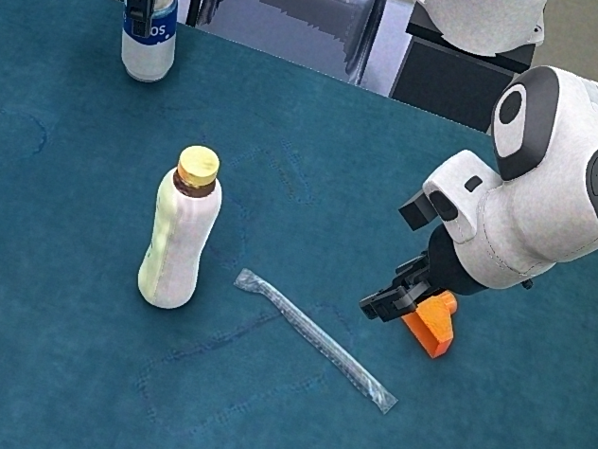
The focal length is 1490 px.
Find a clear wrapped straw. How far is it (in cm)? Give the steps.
Position in the image: (350, 369)
Edges: (239, 273), (392, 406)
Apparent span = √((392 - 239)² + (406 - 273)²) = 203 px
Physical span ≈ 22.4 cm
Distance = focal length · physical span / apparent span = 1490 · 22.4 / 203 = 164.4 cm
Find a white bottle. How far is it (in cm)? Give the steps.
Position in the image: (179, 243)
Edges: (153, 232), (204, 245)
Apparent span = √((204 - 153)² + (245 - 232)²) = 53 px
Physical span ≈ 5.4 cm
Distance = focal length · physical span / apparent span = 1490 · 5.4 / 53 = 151.8 cm
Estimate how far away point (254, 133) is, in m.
1.816
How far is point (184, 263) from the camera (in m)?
1.560
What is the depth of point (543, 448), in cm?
160.1
